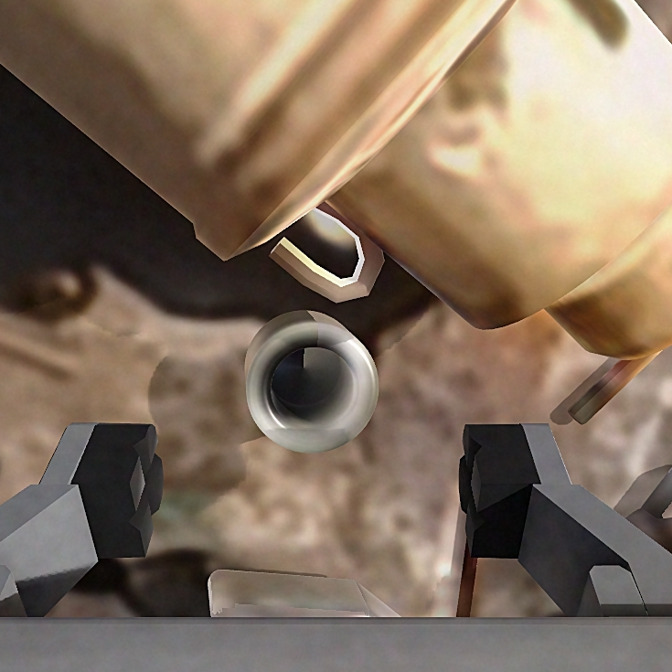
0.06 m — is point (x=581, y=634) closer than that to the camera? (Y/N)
N
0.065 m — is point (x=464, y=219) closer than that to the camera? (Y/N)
N
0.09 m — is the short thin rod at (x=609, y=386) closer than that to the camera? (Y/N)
N
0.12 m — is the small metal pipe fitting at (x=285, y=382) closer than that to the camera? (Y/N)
N
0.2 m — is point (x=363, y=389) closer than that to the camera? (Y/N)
Y
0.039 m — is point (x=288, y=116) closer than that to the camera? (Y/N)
N
